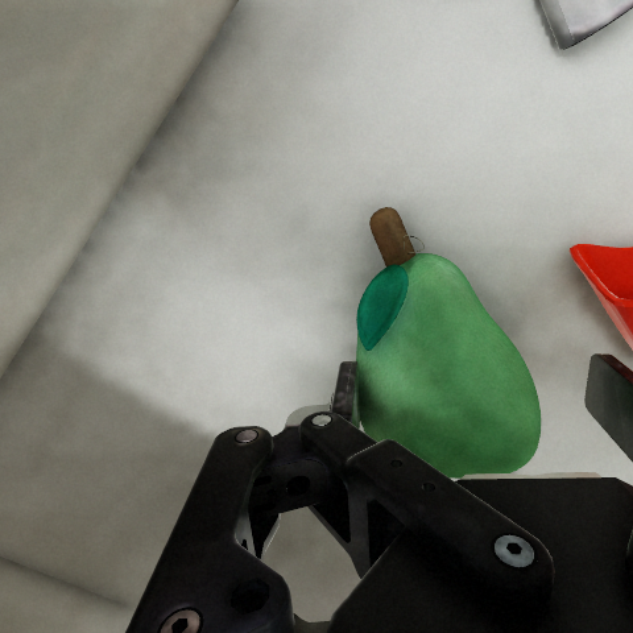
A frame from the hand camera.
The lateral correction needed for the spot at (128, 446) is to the left.
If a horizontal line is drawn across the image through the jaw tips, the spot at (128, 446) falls below it.
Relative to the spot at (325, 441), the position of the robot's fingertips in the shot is higher.
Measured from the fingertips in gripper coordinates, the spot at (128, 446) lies 5.9 inches left, 2.0 inches down and 0.7 inches forward.
